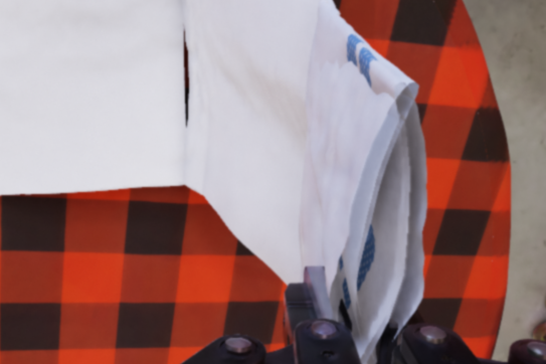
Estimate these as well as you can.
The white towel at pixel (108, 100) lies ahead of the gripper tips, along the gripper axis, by nineteen centimetres.
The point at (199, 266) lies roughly twenty-six centimetres from the fingertips.
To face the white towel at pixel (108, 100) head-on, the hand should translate eleven centimetres to the left and four centimetres up.
